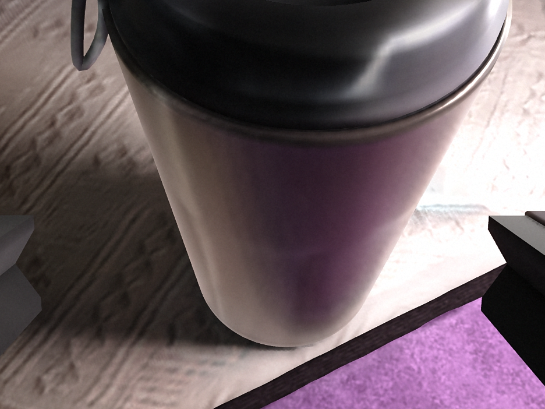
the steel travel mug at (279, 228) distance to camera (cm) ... 14.9
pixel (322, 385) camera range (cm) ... 23.6
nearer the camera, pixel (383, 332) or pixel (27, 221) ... pixel (27, 221)
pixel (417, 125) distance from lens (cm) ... 11.9
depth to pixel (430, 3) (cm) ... 10.8
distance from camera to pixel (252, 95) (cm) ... 11.2
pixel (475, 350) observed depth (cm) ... 24.5
